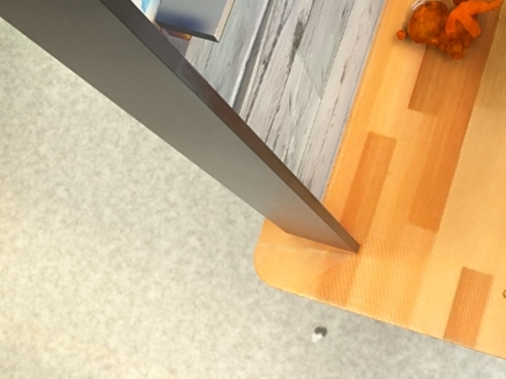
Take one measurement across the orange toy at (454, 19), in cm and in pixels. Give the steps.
Physical size ≈ 7.0 cm
Endpoints: (414, 2), (480, 30)
Size in pixels = √((480 - 414)² + (30 - 2)²) = 72 px
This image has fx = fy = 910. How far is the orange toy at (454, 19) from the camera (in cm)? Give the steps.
Distance from the camera = focal length · physical size / size in pixels = 910 · 7.0 / 72 = 88.5 cm
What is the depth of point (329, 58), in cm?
74.4
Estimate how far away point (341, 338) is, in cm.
138.2
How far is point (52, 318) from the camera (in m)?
1.458
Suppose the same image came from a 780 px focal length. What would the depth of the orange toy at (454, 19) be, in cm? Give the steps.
Distance from the camera = focal length · physical size / size in pixels = 780 · 7.0 / 72 = 75.8 cm
